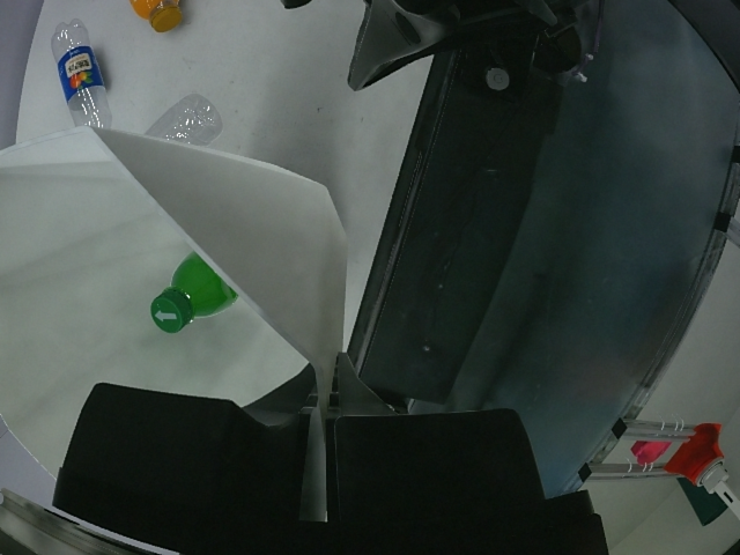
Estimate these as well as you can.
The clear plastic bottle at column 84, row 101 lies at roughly 0.31 meters from the camera.
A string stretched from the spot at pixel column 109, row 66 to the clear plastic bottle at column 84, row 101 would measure 0.08 meters.
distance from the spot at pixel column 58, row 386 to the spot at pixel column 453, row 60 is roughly 0.48 meters
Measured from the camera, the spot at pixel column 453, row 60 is 0.34 meters away.
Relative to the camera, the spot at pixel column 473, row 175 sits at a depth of 0.38 meters.
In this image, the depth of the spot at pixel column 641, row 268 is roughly 0.40 meters.
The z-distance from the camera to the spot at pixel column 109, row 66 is 0.34 meters.
